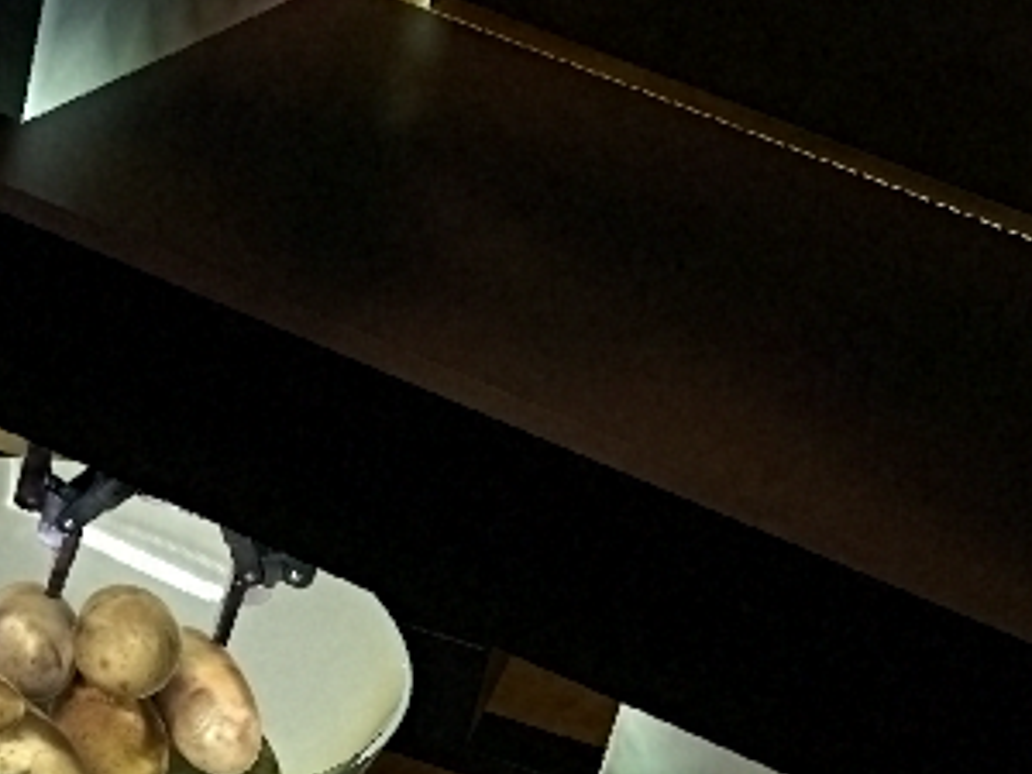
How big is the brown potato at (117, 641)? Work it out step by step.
True span ≈ 5.0 cm
Endpoints: (73, 641), (182, 641)
Apparent span = 182 − 73 = 109 px
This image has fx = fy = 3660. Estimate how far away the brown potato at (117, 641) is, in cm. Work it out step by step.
Depth = focal length × true span / apparent span = 3660 × 5.0 / 109 = 167.9 cm
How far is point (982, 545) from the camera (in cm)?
93.2
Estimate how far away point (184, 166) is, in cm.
103.8
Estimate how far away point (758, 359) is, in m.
1.00
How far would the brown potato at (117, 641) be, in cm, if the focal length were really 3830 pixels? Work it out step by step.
Depth = focal length × true span / apparent span = 3830 × 5.0 / 109 = 175.7 cm
